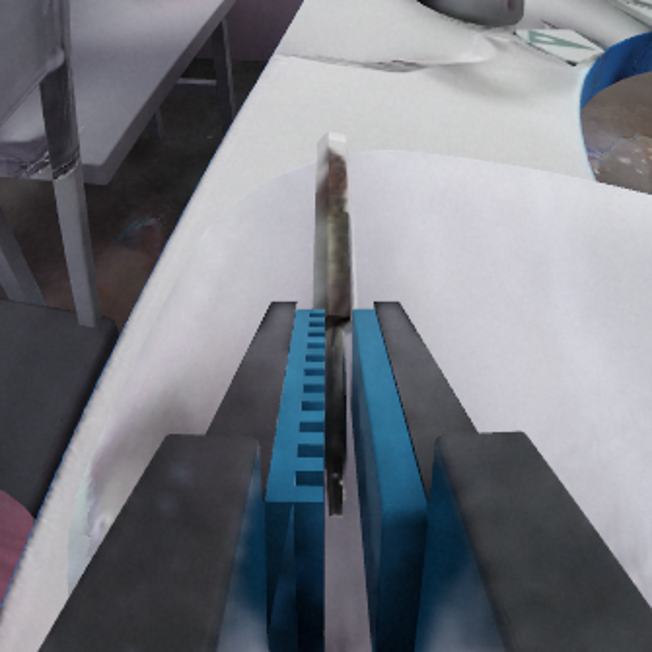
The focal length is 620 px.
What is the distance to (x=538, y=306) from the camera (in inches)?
4.70

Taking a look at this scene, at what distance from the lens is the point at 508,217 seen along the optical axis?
0.448 ft

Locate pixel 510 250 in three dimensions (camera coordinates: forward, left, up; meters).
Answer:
(0.129, -0.040, 0.016)

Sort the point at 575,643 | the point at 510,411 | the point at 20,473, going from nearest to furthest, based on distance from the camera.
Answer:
the point at 575,643 → the point at 510,411 → the point at 20,473

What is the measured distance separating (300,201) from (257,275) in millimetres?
25

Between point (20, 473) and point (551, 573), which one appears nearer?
point (551, 573)

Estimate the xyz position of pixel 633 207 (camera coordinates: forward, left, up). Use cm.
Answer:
(14.2, -7.8, 2.9)

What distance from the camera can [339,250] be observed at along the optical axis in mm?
95

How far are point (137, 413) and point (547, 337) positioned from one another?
7.9 centimetres

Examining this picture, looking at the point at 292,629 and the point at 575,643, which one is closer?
the point at 575,643

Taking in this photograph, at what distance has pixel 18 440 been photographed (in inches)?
20.49

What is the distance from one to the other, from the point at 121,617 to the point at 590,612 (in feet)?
0.06

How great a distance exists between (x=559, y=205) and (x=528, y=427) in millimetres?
63

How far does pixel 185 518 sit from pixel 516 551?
0.01m

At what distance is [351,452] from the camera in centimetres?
10.2

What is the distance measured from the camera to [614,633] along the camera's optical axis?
20 millimetres

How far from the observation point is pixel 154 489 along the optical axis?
31mm

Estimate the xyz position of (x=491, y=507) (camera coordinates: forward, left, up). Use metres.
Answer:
(0.029, -0.008, -0.009)

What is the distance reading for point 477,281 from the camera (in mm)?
124

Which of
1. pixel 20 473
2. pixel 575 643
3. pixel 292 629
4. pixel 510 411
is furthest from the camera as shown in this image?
pixel 20 473

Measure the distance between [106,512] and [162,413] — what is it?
2.1 centimetres

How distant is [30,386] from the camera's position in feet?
1.83
